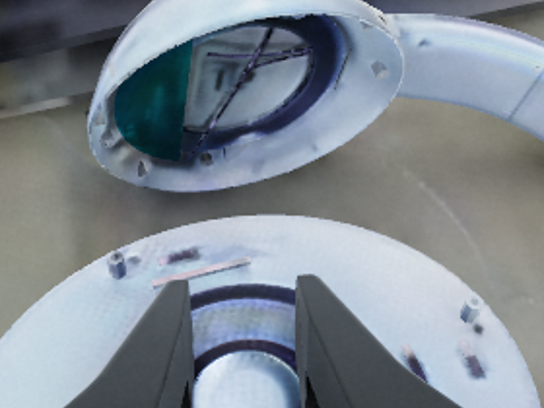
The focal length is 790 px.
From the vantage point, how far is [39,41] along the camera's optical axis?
10.40 inches

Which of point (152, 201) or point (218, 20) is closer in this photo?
point (218, 20)

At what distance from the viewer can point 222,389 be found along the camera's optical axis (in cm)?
11.5

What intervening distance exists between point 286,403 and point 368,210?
0.478ft

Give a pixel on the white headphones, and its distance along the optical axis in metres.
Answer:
[193, 59], 0.217 metres

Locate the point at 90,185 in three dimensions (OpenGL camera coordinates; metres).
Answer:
(-0.060, 0.006, -0.259)

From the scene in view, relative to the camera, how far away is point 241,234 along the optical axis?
5.46 inches

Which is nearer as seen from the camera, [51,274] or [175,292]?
[175,292]

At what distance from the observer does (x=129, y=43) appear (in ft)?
0.640

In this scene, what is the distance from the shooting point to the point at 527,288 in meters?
0.240

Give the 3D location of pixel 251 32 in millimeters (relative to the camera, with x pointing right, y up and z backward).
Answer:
(-6, 47, -216)

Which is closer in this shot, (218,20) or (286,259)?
(286,259)

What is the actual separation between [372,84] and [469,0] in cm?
7.7

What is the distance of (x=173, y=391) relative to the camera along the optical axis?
87mm

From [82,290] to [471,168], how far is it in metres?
0.166

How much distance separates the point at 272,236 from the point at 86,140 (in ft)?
0.481

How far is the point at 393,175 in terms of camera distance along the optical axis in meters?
0.261

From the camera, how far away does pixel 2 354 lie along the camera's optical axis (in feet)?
0.404
